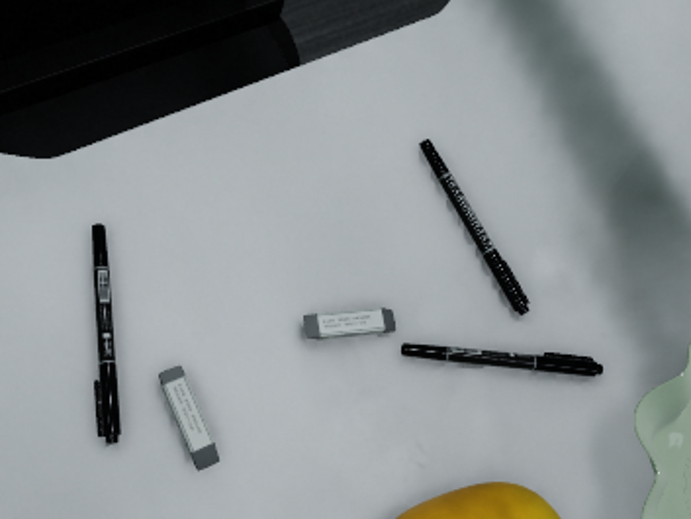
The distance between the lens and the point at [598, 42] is 29.4 inches.
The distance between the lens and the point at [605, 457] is 25.2 inches.
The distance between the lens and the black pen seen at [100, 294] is 22.8 inches.
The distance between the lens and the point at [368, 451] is 23.6 inches.
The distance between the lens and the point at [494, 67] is 28.2 inches.
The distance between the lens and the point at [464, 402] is 24.7 inches.
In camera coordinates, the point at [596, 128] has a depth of 28.4 inches.
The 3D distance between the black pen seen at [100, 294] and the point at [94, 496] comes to 4.9 inches.
